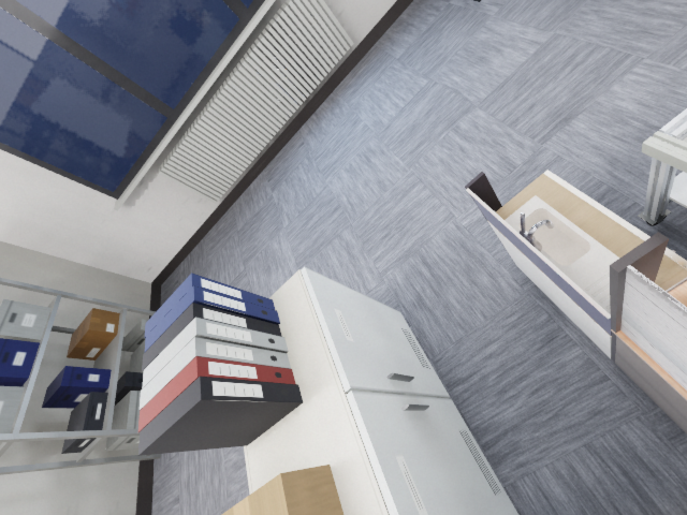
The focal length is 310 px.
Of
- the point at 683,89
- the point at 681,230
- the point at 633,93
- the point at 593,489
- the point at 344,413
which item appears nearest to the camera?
the point at 344,413

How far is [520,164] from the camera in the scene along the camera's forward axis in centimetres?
144.8

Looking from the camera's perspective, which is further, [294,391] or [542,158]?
[542,158]

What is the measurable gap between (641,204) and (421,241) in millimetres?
880

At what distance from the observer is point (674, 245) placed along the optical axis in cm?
99.7

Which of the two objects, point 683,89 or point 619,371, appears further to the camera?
point 683,89

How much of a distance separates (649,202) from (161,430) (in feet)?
4.878

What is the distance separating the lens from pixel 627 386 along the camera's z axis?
951 millimetres

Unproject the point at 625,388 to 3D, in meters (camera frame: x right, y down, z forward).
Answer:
(0.901, 0.419, 0.953)

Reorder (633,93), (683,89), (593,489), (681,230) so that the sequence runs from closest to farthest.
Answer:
(593,489), (681,230), (683,89), (633,93)

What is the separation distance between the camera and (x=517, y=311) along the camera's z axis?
1.229m

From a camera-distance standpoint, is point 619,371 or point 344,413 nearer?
point 344,413

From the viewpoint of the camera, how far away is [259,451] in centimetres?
88.7

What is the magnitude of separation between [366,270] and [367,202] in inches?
19.03

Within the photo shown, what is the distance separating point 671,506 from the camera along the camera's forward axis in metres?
0.814

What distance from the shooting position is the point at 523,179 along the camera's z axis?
1.412 m

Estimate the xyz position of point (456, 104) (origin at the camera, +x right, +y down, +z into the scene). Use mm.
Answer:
(684, -916, 1839)

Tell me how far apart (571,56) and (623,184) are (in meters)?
0.778

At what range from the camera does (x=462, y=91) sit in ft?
6.065

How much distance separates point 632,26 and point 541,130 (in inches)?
22.56

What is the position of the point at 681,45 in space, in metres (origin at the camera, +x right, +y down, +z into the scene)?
(1.364, -0.855, 1.194)

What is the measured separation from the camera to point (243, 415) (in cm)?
77.3

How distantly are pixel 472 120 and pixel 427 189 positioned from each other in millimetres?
457
